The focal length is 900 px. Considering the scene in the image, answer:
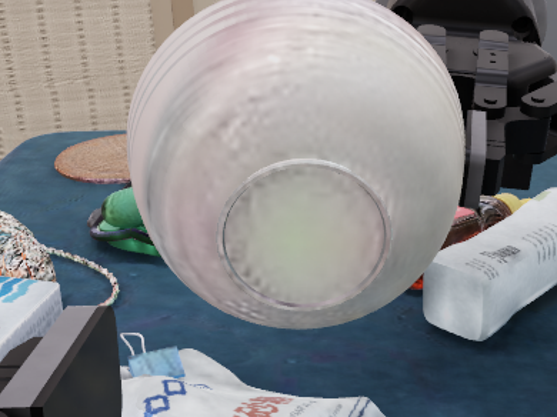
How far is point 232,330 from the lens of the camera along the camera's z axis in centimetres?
65.4

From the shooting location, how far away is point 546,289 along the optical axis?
0.661m

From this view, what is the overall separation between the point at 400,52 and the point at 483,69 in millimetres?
82

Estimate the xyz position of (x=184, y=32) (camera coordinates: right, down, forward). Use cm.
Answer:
(-3.0, -5.6, 28.6)

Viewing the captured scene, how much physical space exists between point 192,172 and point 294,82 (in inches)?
1.57

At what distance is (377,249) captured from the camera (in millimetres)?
265

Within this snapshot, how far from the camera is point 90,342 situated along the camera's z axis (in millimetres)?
136

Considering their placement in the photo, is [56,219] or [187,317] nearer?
[187,317]

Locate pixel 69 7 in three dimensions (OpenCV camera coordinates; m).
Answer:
(-0.322, -0.310, 1.397)

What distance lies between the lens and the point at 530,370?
1.923 ft

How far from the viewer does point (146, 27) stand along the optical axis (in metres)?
1.435

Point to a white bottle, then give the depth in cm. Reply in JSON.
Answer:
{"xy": [507, 273], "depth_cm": 60.8}

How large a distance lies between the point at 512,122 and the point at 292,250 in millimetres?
110

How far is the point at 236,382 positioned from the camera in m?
0.548

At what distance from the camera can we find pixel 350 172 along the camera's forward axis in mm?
251

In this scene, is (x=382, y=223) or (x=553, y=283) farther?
(x=553, y=283)

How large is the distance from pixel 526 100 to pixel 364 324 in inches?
13.71

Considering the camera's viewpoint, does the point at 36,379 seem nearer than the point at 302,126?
Yes

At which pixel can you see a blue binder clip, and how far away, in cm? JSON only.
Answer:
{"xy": [172, 364], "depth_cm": 54.4}
